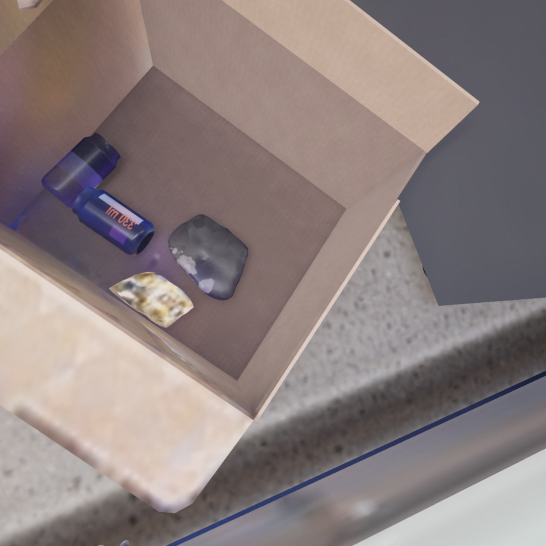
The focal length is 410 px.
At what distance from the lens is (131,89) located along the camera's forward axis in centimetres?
74.1

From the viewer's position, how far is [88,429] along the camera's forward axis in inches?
17.38

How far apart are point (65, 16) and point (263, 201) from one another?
0.394 metres

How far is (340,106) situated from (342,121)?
0.026 m

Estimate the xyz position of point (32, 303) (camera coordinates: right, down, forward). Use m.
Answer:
(-0.255, 0.033, 0.433)

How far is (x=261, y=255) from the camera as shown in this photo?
2.435 feet

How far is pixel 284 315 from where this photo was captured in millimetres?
675

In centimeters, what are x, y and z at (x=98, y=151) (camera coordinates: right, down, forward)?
(-28.1, -19.7, 65.6)

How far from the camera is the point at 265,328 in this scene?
0.727 metres

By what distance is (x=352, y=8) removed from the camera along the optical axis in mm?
394

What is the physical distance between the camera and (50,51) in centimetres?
51.4

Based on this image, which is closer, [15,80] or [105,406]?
[105,406]

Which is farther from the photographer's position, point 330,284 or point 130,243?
point 130,243

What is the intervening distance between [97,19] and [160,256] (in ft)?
1.169

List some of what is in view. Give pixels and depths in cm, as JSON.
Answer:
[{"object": "mottled yellow-brown wedge", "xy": [156, 300], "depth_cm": 62.3}, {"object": "dark can", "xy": [74, 179], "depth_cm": 64.6}, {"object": "blue can", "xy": [98, 215], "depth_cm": 64.3}]

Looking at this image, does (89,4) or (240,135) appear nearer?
(89,4)

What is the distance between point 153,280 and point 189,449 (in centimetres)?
28.6

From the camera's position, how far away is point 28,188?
66.0 cm
